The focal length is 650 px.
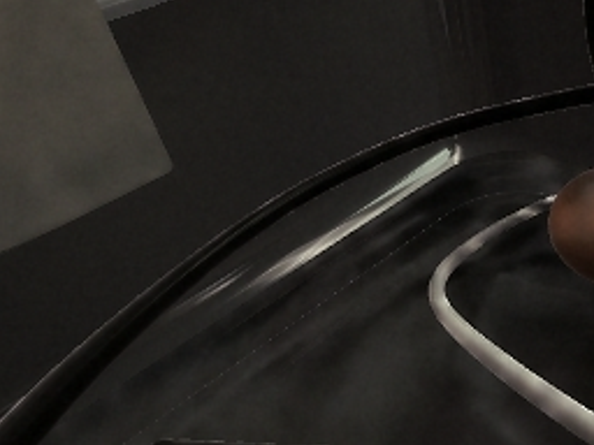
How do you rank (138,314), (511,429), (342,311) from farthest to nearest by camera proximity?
(342,311)
(511,429)
(138,314)

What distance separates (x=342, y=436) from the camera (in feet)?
0.500

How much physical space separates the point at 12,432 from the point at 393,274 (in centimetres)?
13.4

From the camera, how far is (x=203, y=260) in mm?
132

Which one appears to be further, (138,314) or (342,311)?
(342,311)

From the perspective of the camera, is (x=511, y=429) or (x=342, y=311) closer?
(x=511, y=429)

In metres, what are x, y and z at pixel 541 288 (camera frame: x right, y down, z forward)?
(0.068, 0.019, 0.172)

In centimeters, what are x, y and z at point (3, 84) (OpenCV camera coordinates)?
(-6.8, -3.3, 17.2)

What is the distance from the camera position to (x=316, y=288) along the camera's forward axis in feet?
0.690

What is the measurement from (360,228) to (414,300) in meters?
0.050

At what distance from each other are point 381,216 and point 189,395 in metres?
0.090

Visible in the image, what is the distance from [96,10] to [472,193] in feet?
0.434

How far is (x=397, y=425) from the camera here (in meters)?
0.150

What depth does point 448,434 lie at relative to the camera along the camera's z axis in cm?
14.2

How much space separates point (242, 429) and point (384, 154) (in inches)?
3.07

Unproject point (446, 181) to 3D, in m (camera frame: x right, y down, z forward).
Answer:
(0.058, -0.015, 0.242)

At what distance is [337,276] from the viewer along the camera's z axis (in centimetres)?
21.2

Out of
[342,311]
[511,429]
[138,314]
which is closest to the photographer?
[138,314]

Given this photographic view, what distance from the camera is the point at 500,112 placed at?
6.87 inches

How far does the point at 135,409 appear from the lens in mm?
189

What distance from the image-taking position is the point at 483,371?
0.505 feet

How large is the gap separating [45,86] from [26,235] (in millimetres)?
38
